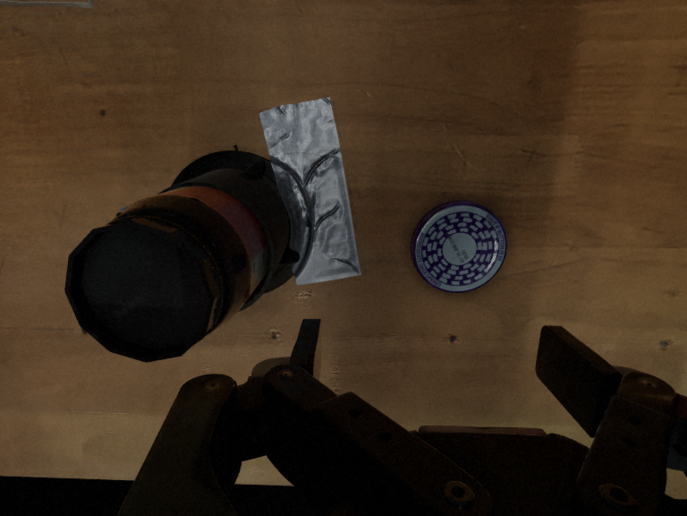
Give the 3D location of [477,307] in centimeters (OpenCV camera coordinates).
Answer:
(10.1, 3.7, 29.8)

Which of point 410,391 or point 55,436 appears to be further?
point 55,436

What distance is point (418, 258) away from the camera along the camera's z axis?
0.280 metres

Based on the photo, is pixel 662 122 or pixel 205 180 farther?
pixel 662 122

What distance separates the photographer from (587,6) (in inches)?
9.46

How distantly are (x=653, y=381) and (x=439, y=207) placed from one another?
0.179 metres

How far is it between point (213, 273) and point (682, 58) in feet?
1.006

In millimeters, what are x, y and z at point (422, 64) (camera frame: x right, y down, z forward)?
(51, -123, 253)

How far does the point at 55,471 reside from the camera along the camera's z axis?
35.9 cm

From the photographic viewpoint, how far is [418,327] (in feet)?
0.999

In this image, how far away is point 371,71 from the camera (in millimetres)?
255

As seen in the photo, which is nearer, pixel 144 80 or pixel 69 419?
pixel 144 80

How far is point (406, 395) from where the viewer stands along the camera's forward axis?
1.056 feet

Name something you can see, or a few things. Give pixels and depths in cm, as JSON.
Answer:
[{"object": "dark container", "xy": [171, 284], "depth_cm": 16.4}, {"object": "black round holder", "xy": [267, 204], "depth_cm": 23.9}]

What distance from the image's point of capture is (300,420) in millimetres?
92

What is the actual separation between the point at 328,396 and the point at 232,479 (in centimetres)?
3.4

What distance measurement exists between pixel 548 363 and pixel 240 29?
0.836ft

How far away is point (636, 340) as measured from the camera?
0.986 ft
